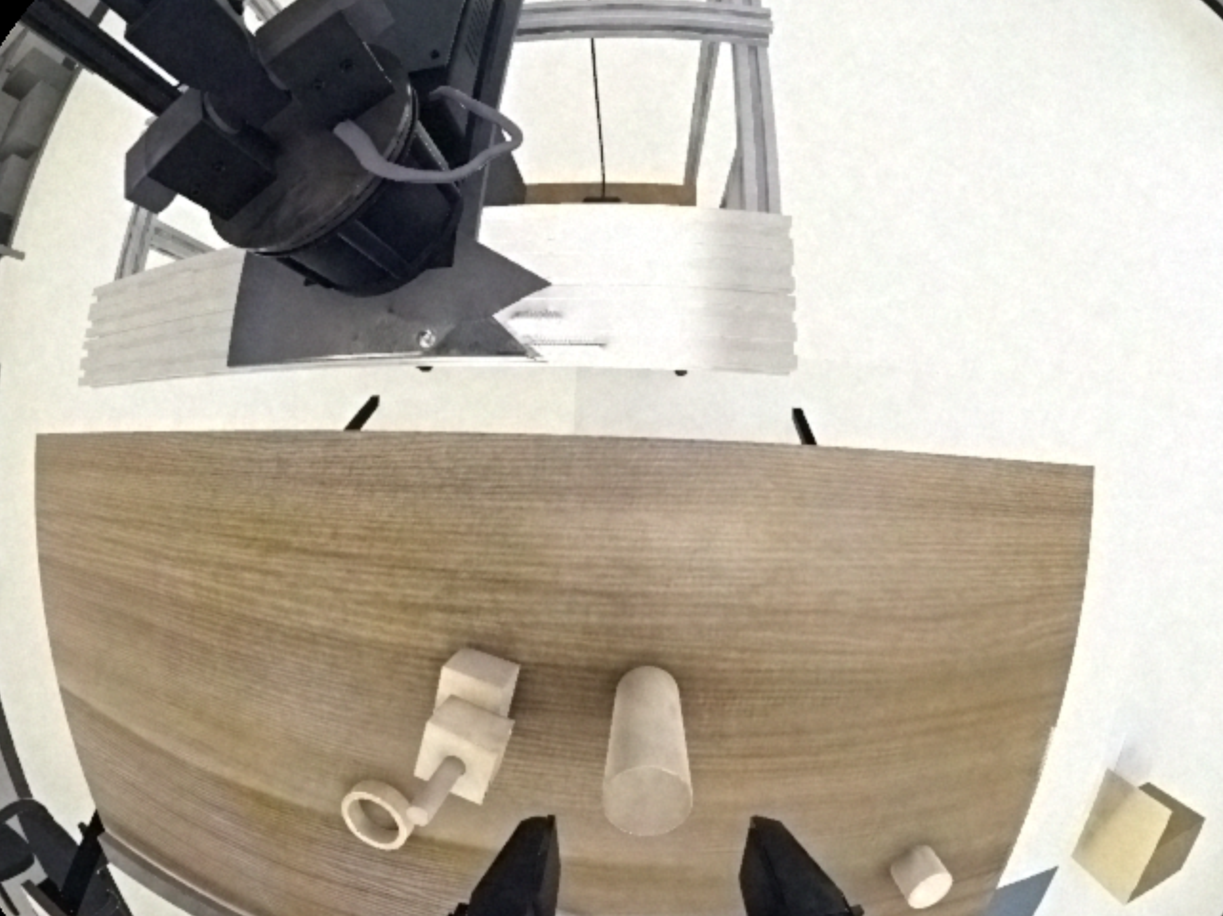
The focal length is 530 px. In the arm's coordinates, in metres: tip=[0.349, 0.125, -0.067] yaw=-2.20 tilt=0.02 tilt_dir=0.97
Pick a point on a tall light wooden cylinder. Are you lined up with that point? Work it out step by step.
Tall light wooden cylinder: pixel (649, 806)
Where the gripper would land: (650, 813)
Offset right in the image: about 0.000 m
Offset up in the image: about 0.003 m
Image right, in the arm's axes = (cos(yaw), sin(yaw)) = (cos(-2.20), sin(-2.20)) = (-0.589, -0.808)
Image up, in the arm's axes = (-sin(yaw), cos(yaw)) = (0.808, -0.589)
Move = offset right * image right + offset up * image up = 0.000 * (-0.589, -0.808) + 0.003 * (0.808, -0.589) = (0.002, -0.002) m
New position = tip + move = (0.349, 0.125) + (0.002, -0.002) = (0.351, 0.123) m
Length of the move = sqrt(0.002^2 + (-0.002)^2) = 0.003 m
Lined up (within 0.02 m)? 0.003 < 0.02, so yes
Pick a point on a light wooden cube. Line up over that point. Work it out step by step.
Light wooden cube: pixel (479, 682)
Where the gripper would land: (650, 813)
Offset right in the image: about -0.072 m
Offset up in the image: about 0.019 m
Image right, in the arm's axes = (cos(yaw), sin(yaw)) = (cos(-2.20), sin(-2.20)) = (-0.589, -0.808)
Image up, in the arm's axes = (-sin(yaw), cos(yaw)) = (0.808, -0.589)
Move = offset right * image right + offset up * image up = -0.072 * (-0.589, -0.808) + 0.019 * (0.808, -0.589) = (0.058, 0.047) m
New position = tip + move = (0.349, 0.125) + (0.058, 0.047) = (0.407, 0.172) m
Length of the move = sqrt(0.058^2 + 0.047^2) = 0.075 m
Already lined up (within 0.02 m)? 0.075 >= 0.02, so no
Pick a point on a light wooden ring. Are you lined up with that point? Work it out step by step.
Light wooden ring: pixel (365, 791)
Where the gripper would land: (650, 813)
Offset right in the image: about -0.153 m
Offset up in the image: about -0.065 m (as if seen from straight overhead; perspective puts the point's pixel above the landing spot)
Image right, in the arm's axes = (cos(yaw), sin(yaw)) = (cos(-2.20), sin(-2.20)) = (-0.589, -0.808)
Image up, in the arm's axes = (-sin(yaw), cos(yaw)) = (0.808, -0.589)
Move = offset right * image right + offset up * image up = -0.153 * (-0.589, -0.808) + (-0.065) * (0.808, -0.589) = (0.038, 0.162) m
New position = tip + move = (0.349, 0.125) + (0.038, 0.162) = (0.387, 0.287) m
Length of the move = sqrt(0.038^2 + 0.162^2) = 0.166 m
Lined up (within 0.02 m)? 0.166 >= 0.02, so no
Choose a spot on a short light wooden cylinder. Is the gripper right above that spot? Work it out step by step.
Short light wooden cylinder: pixel (918, 876)
Where the gripper would land: (650, 813)
Offset right in the image: about 0.156 m
Offset up in the image: about -0.119 m
Image right, in the arm's axes = (cos(yaw), sin(yaw)) = (cos(-2.20), sin(-2.20)) = (-0.589, -0.808)
Image up, in the arm's axes = (-sin(yaw), cos(yaw)) = (0.808, -0.589)
Move = offset right * image right + offset up * image up = 0.156 * (-0.589, -0.808) + (-0.119) * (0.808, -0.589) = (-0.188, -0.056) m
New position = tip + move = (0.349, 0.125) + (-0.188, -0.056) = (0.161, 0.069) m
Length of the move = sqrt((-0.188)^2 + (-0.056)^2) = 0.196 m
Lined up (within 0.02 m)? 0.196 >= 0.02, so no
